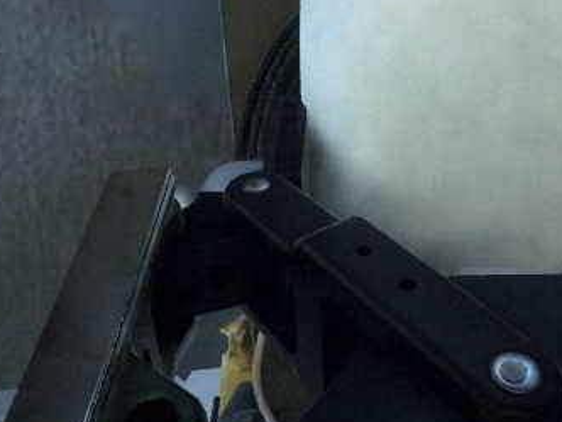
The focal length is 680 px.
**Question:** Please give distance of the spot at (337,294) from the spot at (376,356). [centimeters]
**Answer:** Around 1.0 cm.

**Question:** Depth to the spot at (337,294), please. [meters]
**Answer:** Its depth is about 0.094 m.

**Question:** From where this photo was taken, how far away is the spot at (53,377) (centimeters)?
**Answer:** 8.1 cm, roughly.

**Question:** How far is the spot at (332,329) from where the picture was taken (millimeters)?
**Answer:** The spot at (332,329) sits about 104 mm away.

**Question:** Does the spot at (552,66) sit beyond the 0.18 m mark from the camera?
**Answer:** no

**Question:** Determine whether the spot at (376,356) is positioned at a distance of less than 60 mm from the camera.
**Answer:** no

